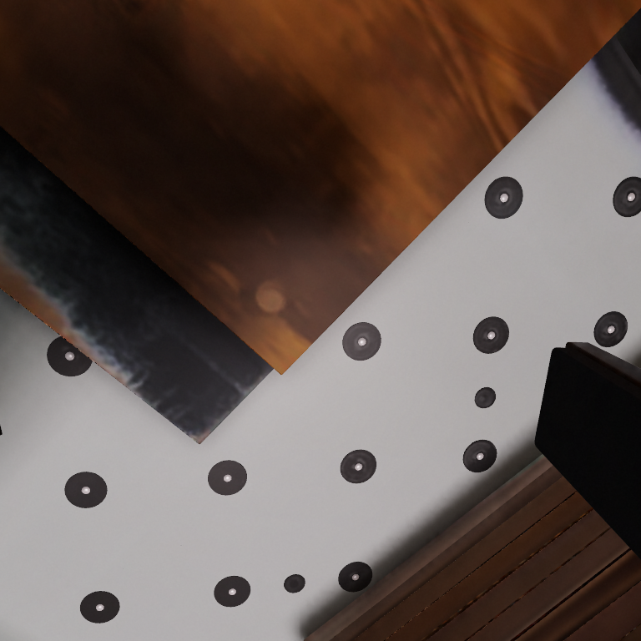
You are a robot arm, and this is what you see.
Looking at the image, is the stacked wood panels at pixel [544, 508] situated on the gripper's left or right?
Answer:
right
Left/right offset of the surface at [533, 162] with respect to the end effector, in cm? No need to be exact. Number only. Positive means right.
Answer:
+12
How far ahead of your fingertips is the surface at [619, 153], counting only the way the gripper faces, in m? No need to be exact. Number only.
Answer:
0.18
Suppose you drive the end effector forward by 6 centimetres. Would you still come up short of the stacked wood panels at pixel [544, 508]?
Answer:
yes
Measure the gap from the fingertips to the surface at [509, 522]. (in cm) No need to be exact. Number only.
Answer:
23
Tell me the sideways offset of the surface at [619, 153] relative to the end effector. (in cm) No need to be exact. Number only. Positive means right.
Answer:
+17
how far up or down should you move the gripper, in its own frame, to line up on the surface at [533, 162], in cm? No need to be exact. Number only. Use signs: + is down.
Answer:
-4
